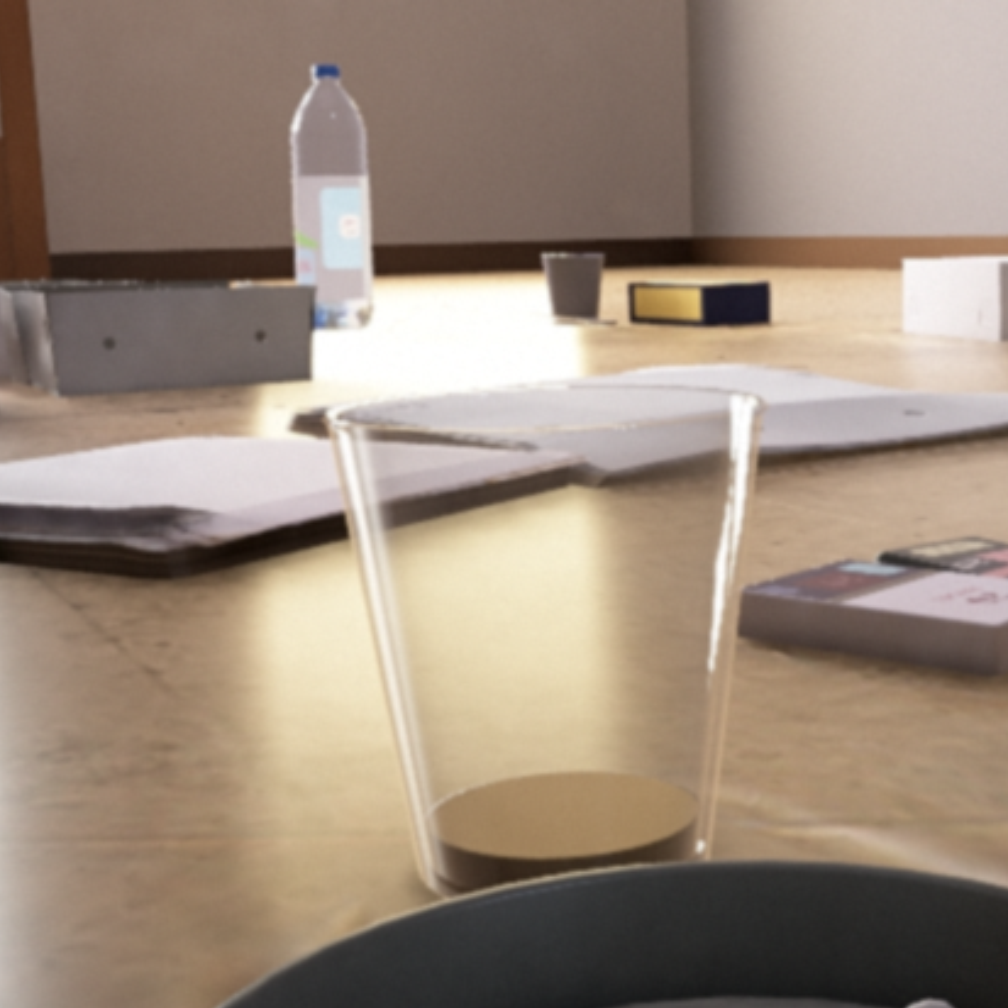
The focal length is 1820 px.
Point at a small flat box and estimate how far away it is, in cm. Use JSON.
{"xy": [992, 630], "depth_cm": 49.1}
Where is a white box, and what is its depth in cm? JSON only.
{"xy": [955, 306], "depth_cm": 187.2}
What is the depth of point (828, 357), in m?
1.65
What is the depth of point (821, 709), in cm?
46.8
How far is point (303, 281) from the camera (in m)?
2.22
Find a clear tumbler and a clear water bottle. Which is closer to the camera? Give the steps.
Clear tumbler: at (557, 582), depth: about 30.8 cm
Clear water bottle: at (320, 162), depth: about 218.6 cm
Comparison: 30.8 < 218.6
Answer: clear tumbler
